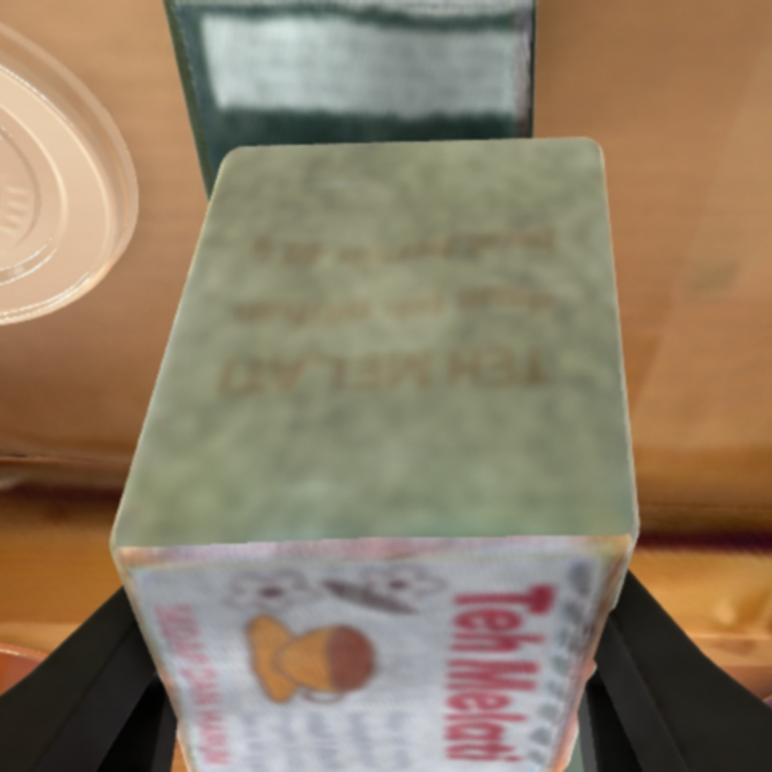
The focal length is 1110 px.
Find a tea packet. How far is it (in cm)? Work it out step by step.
Location: (282, 531)
Endpoints: (135, 454), (632, 454)
Size in pixels = 632 - 135 = 497 px
True size ≈ 5.0 cm
Distance from the camera = focal length × true size / size in pixels = 1110 × 5.0 / 497 = 11.2 cm
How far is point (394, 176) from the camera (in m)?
0.137
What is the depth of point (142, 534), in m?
0.107
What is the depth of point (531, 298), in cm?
12.4
